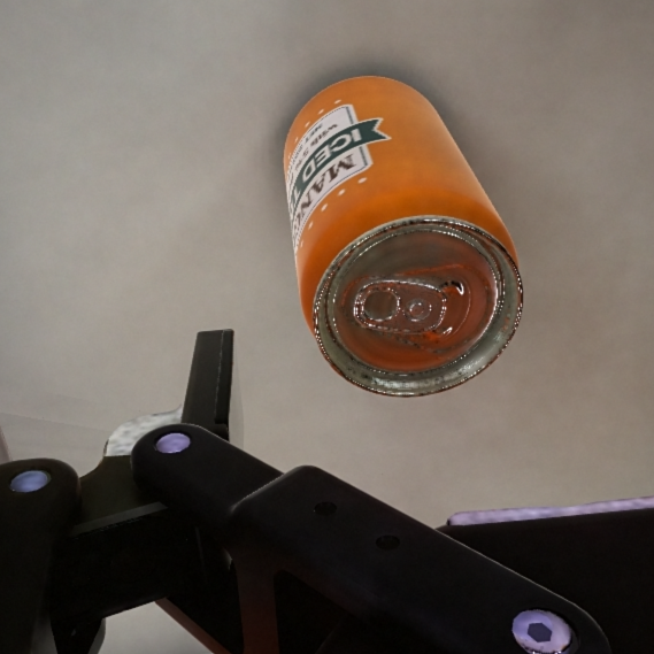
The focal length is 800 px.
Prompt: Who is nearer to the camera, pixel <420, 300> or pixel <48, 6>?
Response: pixel <420, 300>

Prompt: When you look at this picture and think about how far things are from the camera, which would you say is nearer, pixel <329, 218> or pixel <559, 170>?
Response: pixel <329, 218>

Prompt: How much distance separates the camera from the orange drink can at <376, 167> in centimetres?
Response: ~20 centimetres

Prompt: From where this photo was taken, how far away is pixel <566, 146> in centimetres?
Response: ~29 centimetres

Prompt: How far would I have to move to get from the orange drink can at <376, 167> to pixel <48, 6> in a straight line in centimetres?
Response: ~12 centimetres

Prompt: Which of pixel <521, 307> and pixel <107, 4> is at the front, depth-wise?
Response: pixel <521, 307>

